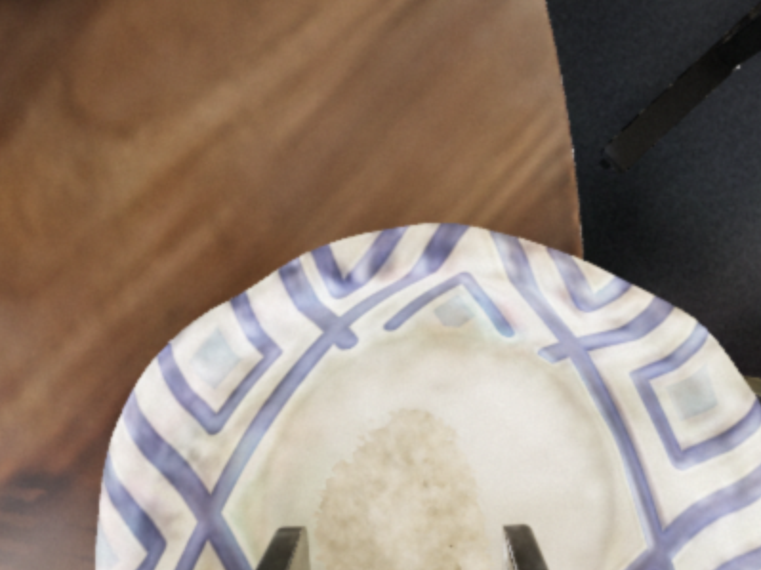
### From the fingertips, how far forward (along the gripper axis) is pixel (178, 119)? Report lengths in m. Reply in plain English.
The axial distance from the jaws to pixel (178, 119) is 0.025 m.

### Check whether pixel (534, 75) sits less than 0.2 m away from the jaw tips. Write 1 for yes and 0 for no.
1

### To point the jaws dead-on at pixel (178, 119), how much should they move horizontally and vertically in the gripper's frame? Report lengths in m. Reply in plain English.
In gripper coordinates, pointing the fingers straight at pixel (178, 119) calls for a shift of 0.061 m left and 0.109 m up.

